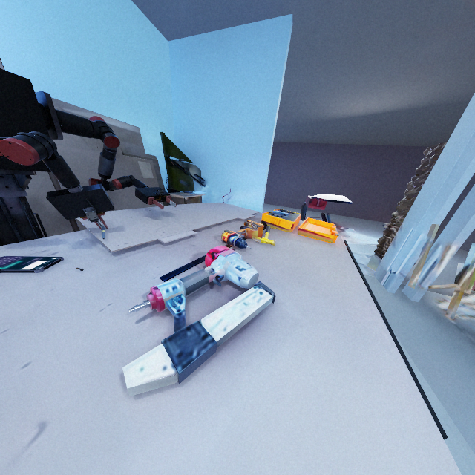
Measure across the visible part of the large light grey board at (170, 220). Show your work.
Real size ≈ 110.9 cm
Edge pixels: (93, 234), (247, 208)
Size in pixels = √((247 − 93)² + (234 − 208)²) = 156 px
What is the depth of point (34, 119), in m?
0.53
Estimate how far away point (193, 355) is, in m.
0.23
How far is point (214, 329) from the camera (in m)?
0.27
